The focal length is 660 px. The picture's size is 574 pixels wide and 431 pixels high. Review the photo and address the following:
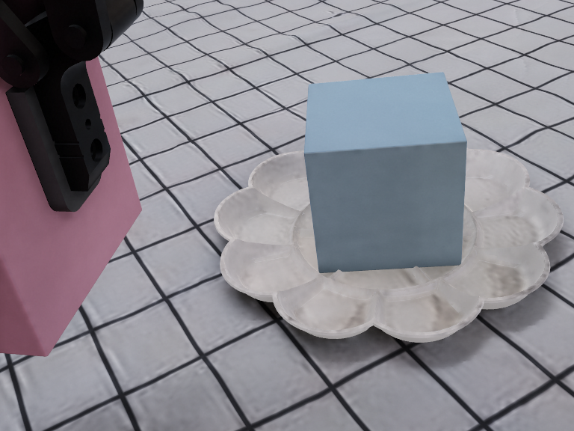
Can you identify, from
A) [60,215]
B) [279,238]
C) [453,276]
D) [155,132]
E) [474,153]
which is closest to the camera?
[60,215]

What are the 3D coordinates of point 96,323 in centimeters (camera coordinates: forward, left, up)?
(31.8, 9.2, -5.2)

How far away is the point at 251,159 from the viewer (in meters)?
0.432

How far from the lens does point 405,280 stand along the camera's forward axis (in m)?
0.318

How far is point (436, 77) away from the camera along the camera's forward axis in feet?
1.078

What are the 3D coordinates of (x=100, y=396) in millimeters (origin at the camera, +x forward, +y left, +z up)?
(280, 80, -77)

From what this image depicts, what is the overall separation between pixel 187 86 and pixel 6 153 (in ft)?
1.284

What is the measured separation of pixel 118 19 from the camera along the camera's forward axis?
0.149 metres

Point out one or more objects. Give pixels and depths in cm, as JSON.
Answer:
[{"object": "light blue cube", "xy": [363, 143], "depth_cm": 28.6}]

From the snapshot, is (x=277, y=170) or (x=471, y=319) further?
(x=277, y=170)

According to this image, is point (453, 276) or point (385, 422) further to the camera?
point (453, 276)

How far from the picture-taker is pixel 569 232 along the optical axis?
337 mm

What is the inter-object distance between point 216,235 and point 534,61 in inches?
11.79

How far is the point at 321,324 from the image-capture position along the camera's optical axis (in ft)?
0.984

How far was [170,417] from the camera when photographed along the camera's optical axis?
0.868ft

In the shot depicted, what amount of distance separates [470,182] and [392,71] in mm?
171

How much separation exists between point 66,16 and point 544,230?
0.267 m

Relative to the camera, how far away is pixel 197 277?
33.9cm
